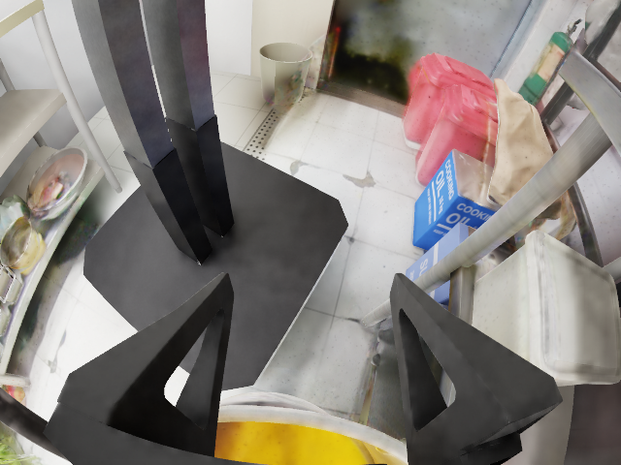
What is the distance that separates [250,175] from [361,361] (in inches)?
26.72

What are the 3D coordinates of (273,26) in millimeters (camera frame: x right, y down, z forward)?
(-205, -1134, 1198)

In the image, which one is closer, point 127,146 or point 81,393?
point 81,393

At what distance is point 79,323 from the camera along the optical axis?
0.696m

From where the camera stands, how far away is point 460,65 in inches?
38.33

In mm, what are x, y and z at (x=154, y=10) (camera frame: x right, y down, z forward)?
(-194, -277, 220)

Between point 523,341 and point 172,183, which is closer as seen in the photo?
point 523,341

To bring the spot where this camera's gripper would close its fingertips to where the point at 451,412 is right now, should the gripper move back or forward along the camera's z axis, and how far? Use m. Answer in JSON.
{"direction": "back", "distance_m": 0.058}

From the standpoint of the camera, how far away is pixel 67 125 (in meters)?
1.023

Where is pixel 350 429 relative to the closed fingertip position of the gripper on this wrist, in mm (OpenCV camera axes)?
(32, 139, 70)

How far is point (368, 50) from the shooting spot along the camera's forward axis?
49.39 inches

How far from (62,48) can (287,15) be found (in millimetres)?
1227

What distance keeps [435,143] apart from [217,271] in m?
0.939

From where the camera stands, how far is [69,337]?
660 millimetres

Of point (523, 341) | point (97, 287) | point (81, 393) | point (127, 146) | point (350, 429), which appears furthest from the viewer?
point (97, 287)

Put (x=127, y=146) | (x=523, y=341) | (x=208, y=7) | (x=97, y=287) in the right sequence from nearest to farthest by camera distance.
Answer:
1. (x=523, y=341)
2. (x=127, y=146)
3. (x=97, y=287)
4. (x=208, y=7)

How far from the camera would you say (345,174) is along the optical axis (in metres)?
1.176

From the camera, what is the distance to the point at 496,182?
617 millimetres

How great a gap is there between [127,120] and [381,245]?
0.927 metres

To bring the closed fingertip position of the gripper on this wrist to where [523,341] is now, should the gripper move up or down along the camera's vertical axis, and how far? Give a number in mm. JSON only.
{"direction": "down", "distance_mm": 96}

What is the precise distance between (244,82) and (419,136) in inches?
41.97

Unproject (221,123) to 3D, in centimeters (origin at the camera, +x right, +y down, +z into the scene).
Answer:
(-44.5, -54.7, 124.8)

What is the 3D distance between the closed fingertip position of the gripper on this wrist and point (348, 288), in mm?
839

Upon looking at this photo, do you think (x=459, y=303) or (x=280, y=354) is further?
(x=280, y=354)

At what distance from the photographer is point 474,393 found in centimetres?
4.5

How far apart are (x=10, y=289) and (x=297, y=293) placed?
0.941 m

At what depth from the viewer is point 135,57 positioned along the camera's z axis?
0.689ft
